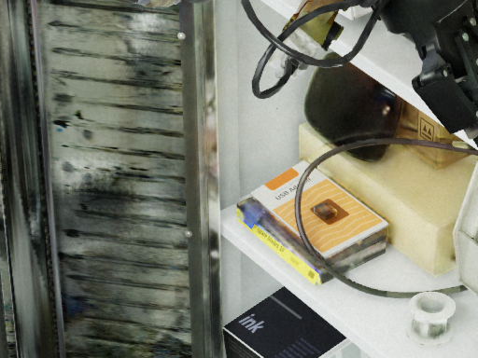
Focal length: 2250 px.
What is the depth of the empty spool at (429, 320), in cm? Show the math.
Physical size ≈ 5.2 cm
Edge pixels: (427, 345), (433, 291)
Size in pixels = √((433 - 427)² + (345 - 291)²) = 54 px
Distance from the camera = focal length · physical size / size in pixels = 2250 · 5.2 / 54 = 216.7 cm
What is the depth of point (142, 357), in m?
2.374
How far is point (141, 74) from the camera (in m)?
2.157
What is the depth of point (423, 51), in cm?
166.6
